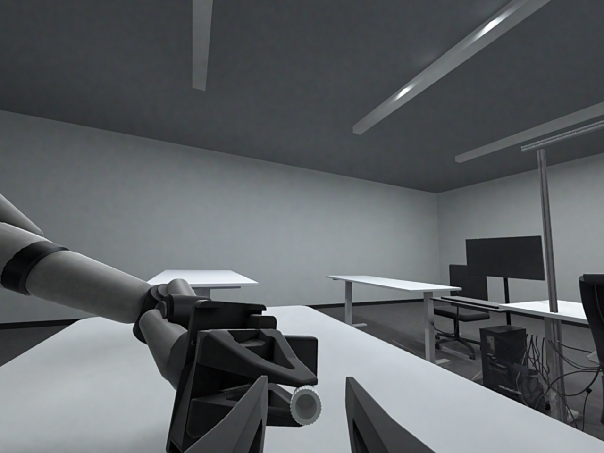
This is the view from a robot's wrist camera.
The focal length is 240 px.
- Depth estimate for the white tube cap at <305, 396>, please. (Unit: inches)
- About 5.4 inches.
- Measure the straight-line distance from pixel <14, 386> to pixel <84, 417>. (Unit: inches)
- About 7.3 inches.
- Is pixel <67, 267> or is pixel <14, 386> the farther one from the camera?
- Pixel <14, 386>.
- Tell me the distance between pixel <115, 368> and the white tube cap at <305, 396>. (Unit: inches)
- About 20.1 inches.
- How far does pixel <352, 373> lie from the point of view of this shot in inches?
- About 18.5 inches.
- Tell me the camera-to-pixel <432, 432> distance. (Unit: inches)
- About 12.4 inches.
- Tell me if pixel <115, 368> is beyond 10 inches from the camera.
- Yes.
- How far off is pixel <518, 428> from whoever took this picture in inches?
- About 12.9 inches.
